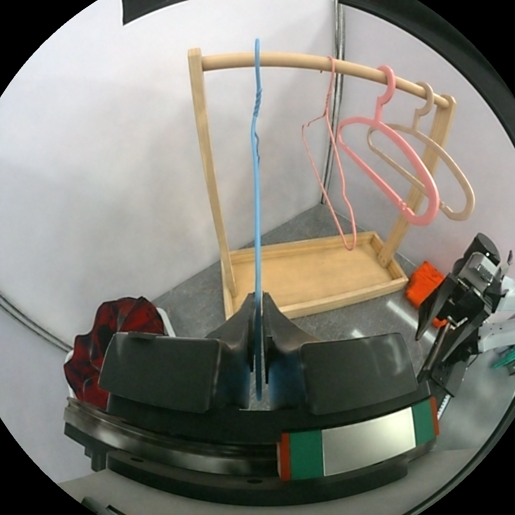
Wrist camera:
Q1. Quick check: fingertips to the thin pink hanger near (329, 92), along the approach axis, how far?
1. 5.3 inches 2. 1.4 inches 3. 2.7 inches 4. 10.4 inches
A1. 4.

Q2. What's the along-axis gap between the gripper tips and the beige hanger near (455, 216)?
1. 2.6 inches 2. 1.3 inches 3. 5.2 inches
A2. 3.

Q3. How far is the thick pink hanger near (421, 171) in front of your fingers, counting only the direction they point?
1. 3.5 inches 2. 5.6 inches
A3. 2.

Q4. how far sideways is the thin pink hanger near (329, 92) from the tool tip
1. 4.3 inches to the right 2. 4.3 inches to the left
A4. 1.

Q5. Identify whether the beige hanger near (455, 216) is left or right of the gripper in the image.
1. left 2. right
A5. 2.

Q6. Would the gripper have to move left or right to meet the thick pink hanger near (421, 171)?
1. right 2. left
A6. 1.

